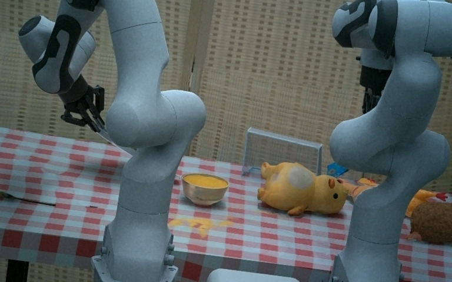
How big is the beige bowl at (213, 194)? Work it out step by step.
Real size ≈ 10.4 cm
Edge pixels: (182, 186), (225, 192)
Apparent size = √((225 − 182)² + (192 − 186)²) = 43 px
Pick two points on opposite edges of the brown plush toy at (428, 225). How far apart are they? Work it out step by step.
Real size ≈ 9.5 cm
Edge pixels: (428, 241), (430, 202)
Apparent size = √((430 − 428)² + (241 − 202)²) = 39 px
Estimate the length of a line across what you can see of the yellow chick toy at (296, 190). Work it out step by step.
Real size ≈ 20.8 cm
Edge pixels: (263, 177), (341, 208)
Apparent size = √((341 − 263)² + (208 − 177)²) = 84 px
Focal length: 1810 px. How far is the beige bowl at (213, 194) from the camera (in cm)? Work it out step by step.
Depth = focal length × real size ÷ apparent size = 1810 × 10.4 ÷ 43 = 437.8 cm
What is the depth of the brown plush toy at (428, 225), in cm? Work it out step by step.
Depth = focal length × real size ÷ apparent size = 1810 × 9.5 ÷ 39 = 440.9 cm
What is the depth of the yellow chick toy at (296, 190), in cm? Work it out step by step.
Depth = focal length × real size ÷ apparent size = 1810 × 20.8 ÷ 84 = 448.2 cm
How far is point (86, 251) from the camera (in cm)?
402.9
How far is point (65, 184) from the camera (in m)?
4.385
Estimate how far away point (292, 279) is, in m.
3.881
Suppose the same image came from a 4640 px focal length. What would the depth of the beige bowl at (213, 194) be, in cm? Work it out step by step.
Depth = focal length × real size ÷ apparent size = 4640 × 10.4 ÷ 43 = 1122.2 cm
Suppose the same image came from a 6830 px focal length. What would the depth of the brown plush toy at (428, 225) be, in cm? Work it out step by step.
Depth = focal length × real size ÷ apparent size = 6830 × 9.5 ÷ 39 = 1663.7 cm
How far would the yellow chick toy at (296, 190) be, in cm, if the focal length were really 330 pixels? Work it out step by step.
Depth = focal length × real size ÷ apparent size = 330 × 20.8 ÷ 84 = 81.7 cm
